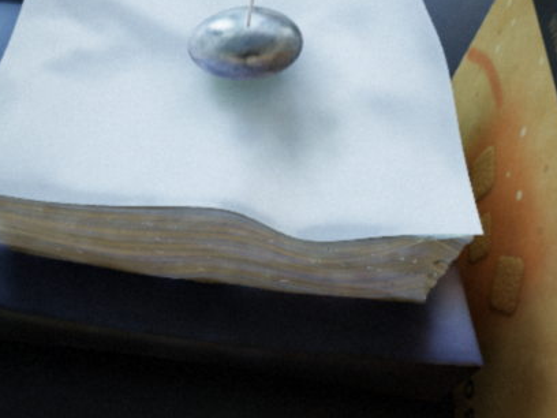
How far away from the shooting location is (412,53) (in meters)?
0.22

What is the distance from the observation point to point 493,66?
0.27 meters

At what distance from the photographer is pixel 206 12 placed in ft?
0.77

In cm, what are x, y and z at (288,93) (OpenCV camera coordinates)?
(0.3, -4.3, 21.6)

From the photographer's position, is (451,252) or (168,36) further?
(168,36)

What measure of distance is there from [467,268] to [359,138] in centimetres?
8.7

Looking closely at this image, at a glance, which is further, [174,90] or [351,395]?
[351,395]

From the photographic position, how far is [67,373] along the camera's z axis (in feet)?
0.72

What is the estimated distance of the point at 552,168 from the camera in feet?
0.67

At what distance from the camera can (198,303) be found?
0.22m

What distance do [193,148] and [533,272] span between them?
12.2cm

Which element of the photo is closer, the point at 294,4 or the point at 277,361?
the point at 277,361

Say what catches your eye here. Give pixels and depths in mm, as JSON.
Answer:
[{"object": "metal weight", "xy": [235, 51], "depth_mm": 198}, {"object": "black napkin holder", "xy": [3, 284], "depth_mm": 200}]

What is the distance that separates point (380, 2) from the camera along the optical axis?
240mm

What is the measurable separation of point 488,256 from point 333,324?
7.0 cm

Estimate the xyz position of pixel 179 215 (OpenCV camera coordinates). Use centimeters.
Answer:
(-3.2, 0.2, 18.1)

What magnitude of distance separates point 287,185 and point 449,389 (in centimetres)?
10.4

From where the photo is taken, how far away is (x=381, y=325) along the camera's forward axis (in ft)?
0.72
